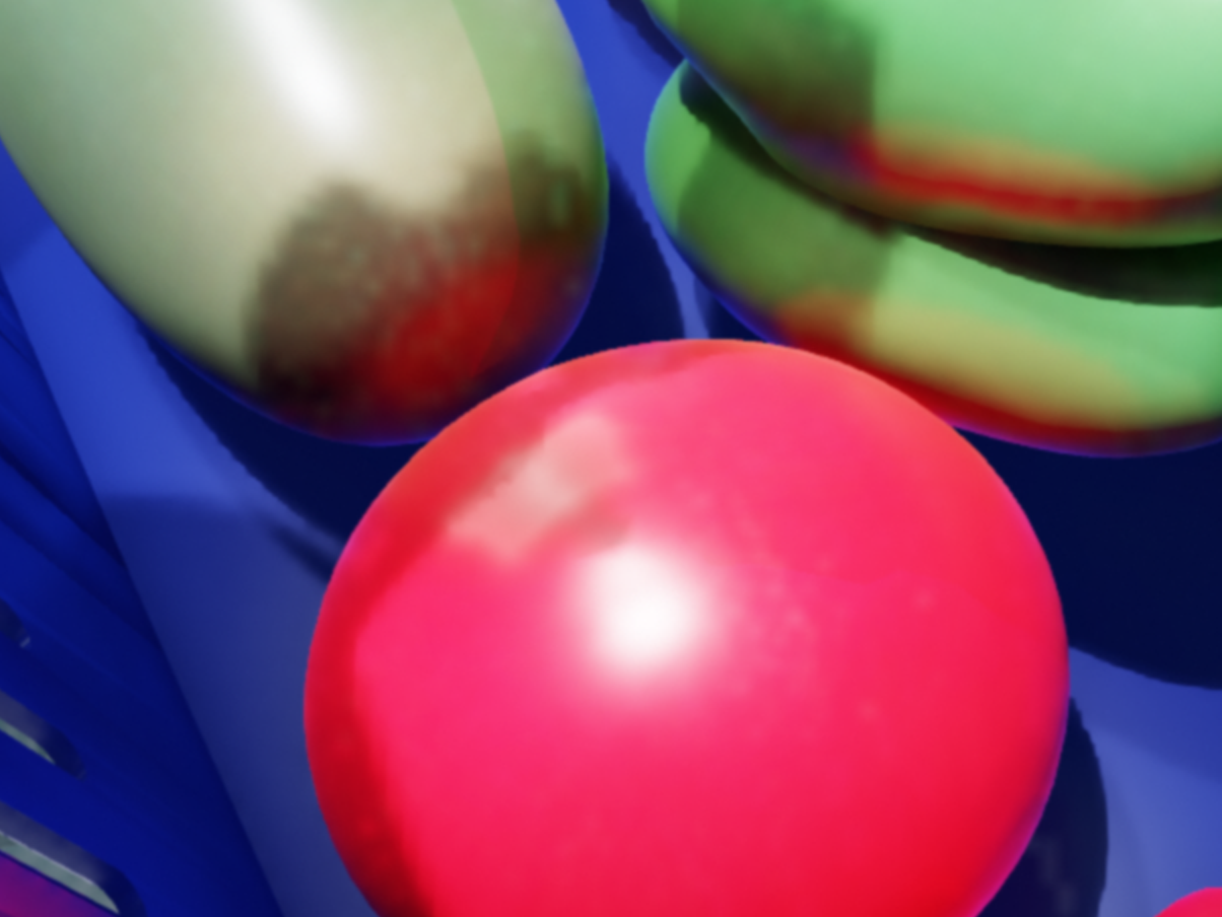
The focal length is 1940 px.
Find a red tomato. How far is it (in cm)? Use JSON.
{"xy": [702, 720], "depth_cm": 14.7}
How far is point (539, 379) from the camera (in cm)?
17.3
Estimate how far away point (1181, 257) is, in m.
0.153
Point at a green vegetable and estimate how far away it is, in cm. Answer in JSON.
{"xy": [306, 103], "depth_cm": 18.3}
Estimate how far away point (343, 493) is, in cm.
23.0
